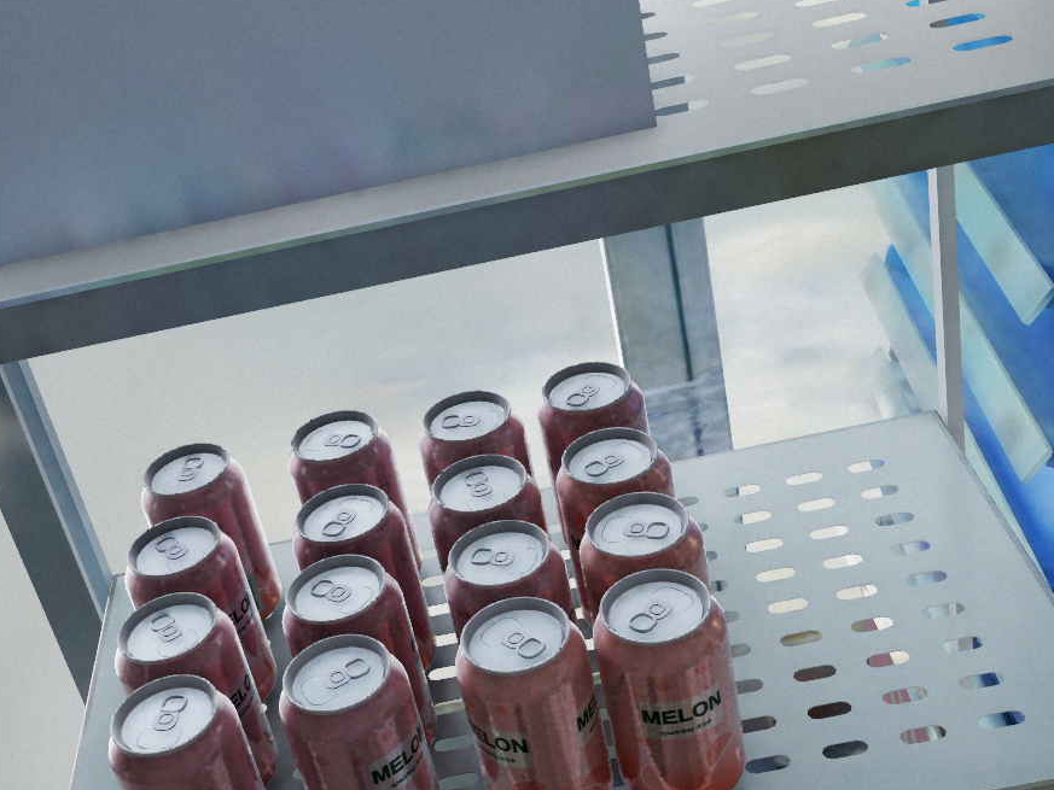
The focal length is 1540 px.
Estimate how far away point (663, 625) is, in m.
0.73
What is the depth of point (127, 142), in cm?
58.7
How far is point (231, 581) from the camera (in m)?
0.86
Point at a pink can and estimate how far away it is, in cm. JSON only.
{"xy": [547, 696], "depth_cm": 72.0}
